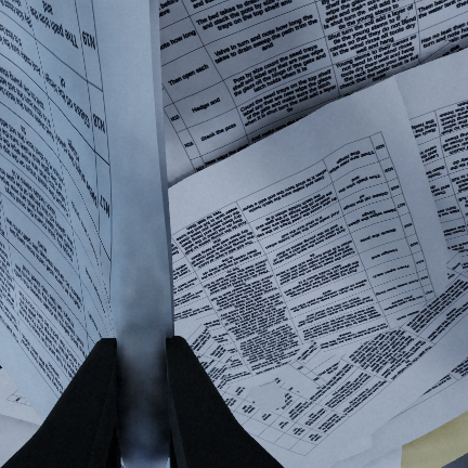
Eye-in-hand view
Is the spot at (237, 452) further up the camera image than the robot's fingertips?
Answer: nope
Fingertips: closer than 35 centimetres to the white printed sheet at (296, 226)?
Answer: yep
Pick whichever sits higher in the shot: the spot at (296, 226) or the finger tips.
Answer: the spot at (296, 226)
